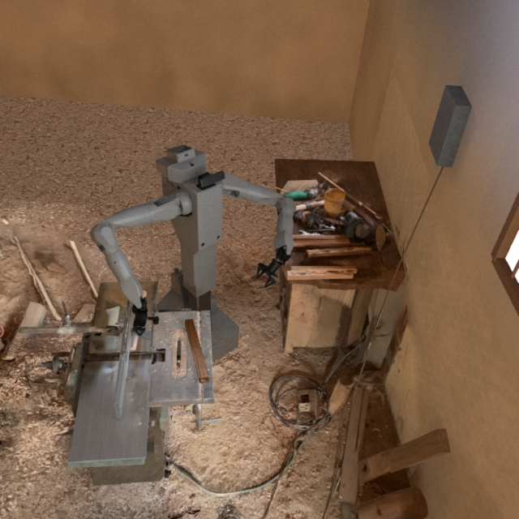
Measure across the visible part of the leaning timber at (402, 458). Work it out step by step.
Actual span ≈ 12.9 cm
Opposite edges: (398, 446), (406, 467)
Apparent span = sqrt((406 - 398)^2 + (467 - 446)^2) = 22 px
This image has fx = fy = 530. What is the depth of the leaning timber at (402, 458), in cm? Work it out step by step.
Distance = focal length * actual span / apparent span = 530 * 12.9 / 22 = 310.8 cm
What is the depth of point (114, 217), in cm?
286.8
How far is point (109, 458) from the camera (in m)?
2.513
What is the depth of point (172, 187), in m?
3.218
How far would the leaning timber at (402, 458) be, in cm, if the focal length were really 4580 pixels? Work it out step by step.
Distance = focal length * actual span / apparent span = 4580 * 12.9 / 22 = 2685.5 cm
